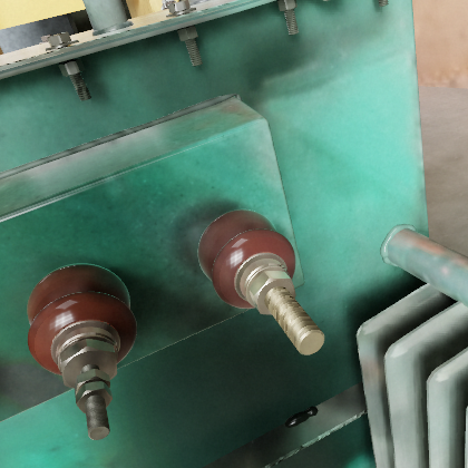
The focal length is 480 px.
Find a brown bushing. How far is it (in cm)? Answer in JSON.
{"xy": [78, 347], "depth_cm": 30.6}
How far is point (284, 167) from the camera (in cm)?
48.9
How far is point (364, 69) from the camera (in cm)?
48.1
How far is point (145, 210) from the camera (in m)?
0.370
